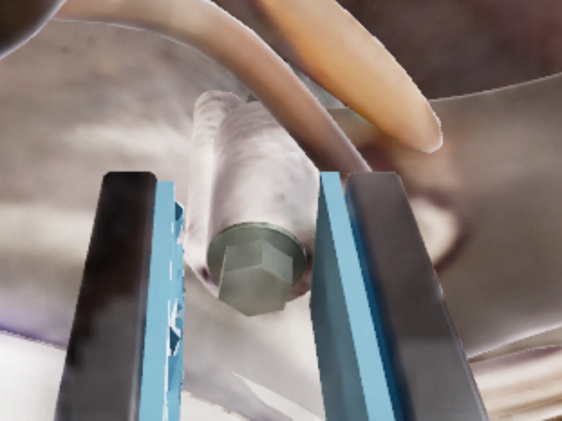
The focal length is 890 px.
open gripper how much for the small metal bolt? My estimate is 11 millimeters.
